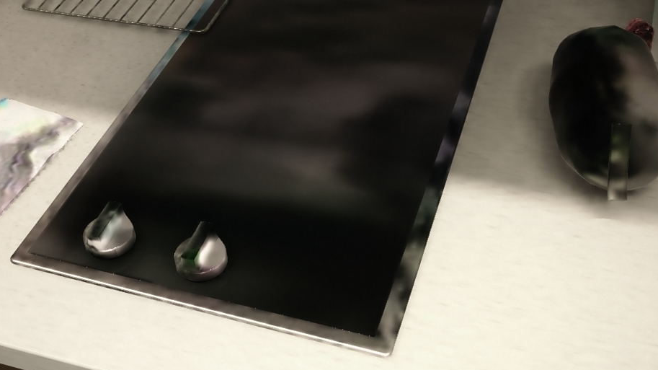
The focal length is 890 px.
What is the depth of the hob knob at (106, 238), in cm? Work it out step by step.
Actual span ≈ 4.0 cm
Edges: (92, 255), (126, 217)
Apparent span = √((126 − 92)² + (255 − 217)²) = 51 px
Distance = focal length × actual span ÷ apparent span = 890 × 4.0 ÷ 51 = 69.8 cm
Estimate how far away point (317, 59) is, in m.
0.861
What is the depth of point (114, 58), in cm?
88.6
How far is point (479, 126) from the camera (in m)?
0.787
